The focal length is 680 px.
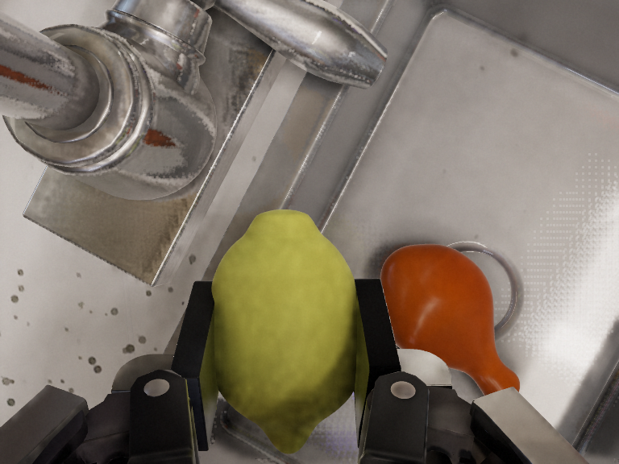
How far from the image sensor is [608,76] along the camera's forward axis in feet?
0.915

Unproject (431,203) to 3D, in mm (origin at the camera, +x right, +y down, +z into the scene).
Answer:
(53, -12, 296)

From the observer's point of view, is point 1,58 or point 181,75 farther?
point 181,75

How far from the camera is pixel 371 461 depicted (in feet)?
0.357

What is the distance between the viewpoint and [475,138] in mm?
293

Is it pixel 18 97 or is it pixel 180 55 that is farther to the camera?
pixel 180 55

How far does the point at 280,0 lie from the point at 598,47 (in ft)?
0.453

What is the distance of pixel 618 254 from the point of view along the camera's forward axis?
0.288 metres

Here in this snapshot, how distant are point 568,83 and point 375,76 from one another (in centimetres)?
12.5

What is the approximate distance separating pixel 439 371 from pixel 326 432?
0.171 meters

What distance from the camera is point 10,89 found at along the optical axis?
0.414 feet

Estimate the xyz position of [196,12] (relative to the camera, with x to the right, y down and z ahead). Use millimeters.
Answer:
(-31, -60, 186)

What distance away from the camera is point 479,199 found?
29.3cm

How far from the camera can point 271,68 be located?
220mm

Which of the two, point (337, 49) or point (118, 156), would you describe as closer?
point (118, 156)

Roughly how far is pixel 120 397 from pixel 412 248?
0.162 metres

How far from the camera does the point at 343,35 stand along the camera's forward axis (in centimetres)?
19.6
